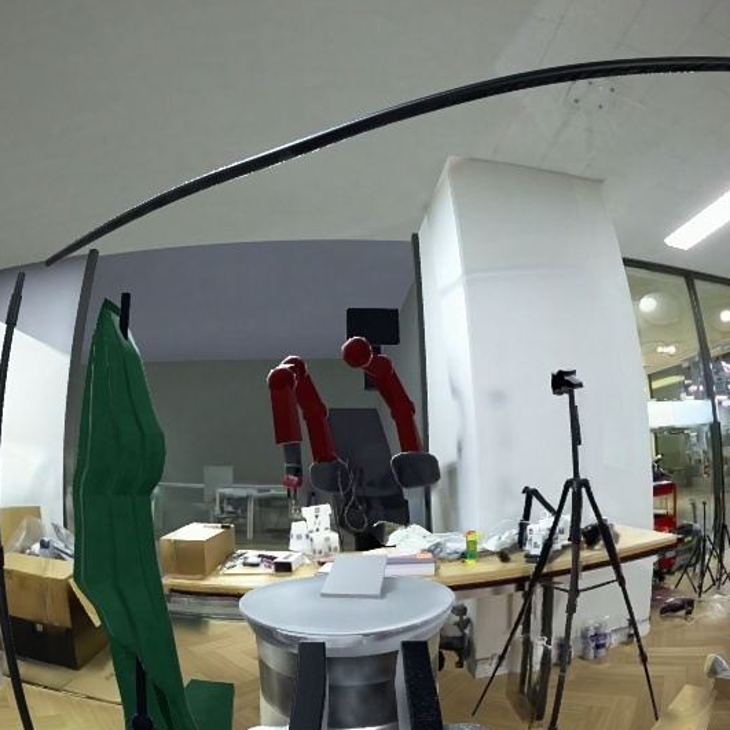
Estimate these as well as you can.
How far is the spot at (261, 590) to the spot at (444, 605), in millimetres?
About 84 mm
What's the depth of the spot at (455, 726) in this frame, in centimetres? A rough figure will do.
About 7 cm
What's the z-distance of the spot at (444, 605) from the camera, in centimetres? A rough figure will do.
About 14 cm
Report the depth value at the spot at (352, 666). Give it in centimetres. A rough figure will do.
About 12 cm
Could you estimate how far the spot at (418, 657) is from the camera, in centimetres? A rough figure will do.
About 9 cm
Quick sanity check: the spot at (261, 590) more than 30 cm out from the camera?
Nope
